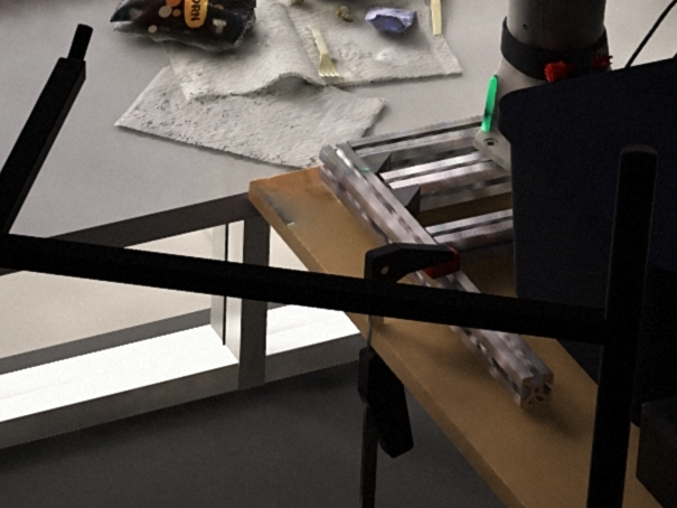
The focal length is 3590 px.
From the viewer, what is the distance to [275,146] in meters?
4.261

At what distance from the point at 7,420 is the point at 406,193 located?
1.337 metres

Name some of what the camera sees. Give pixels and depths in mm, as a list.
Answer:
- white paper towel (293,113): 4321 mm

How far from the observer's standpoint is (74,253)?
3.525 meters

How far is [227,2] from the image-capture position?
4.468 metres

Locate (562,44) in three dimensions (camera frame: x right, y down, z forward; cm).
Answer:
(25.1, -23.5, 402.2)

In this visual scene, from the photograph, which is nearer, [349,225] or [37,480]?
[349,225]

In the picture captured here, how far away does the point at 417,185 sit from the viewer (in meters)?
4.061

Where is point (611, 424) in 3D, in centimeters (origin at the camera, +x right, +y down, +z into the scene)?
(26.7, 16.7, 351.6)

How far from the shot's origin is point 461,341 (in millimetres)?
3872

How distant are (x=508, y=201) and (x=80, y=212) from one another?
0.492 metres

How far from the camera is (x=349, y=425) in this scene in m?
5.326

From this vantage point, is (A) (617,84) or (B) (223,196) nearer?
(A) (617,84)

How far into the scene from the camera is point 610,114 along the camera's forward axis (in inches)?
151.35

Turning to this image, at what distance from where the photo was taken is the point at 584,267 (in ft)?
12.344

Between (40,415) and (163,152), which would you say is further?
(40,415)

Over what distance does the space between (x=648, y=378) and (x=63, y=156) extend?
86.9 centimetres

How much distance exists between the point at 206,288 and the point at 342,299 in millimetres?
135
